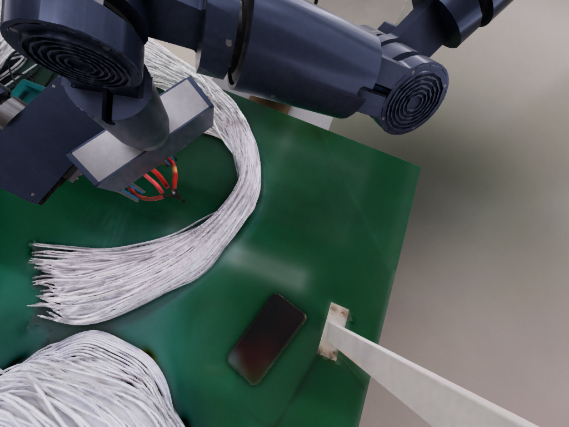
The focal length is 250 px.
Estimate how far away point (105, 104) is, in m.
0.190
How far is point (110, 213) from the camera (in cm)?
54.2
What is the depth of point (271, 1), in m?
0.159
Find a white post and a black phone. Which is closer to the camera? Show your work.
White post: at (409, 376), depth ≈ 23.9 cm
Black phone: at (268, 322), depth ≈ 50.7 cm
Comparison: 23.9 < 50.7
Answer: white post
